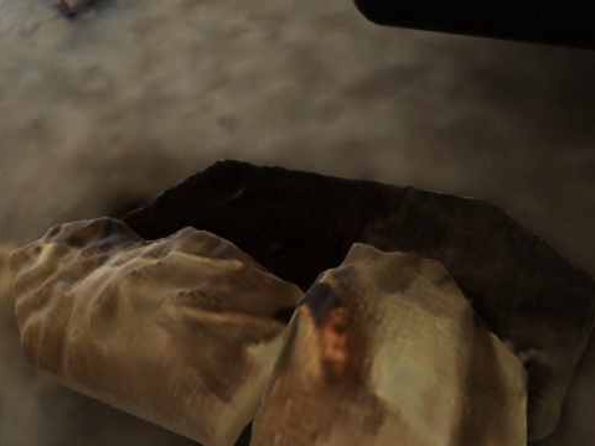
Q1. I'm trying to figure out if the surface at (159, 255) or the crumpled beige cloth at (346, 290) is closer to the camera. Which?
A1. crumpled beige cloth at (346, 290)

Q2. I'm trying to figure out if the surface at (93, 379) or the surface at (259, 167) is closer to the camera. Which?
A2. surface at (93, 379)

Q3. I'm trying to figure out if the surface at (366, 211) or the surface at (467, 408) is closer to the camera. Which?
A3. surface at (467, 408)

